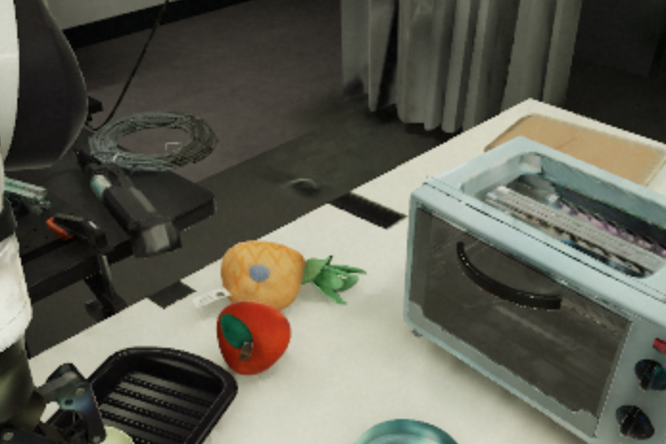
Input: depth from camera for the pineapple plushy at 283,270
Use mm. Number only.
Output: 866
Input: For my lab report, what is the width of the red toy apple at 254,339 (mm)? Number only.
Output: 78
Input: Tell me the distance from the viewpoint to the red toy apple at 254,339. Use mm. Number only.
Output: 774
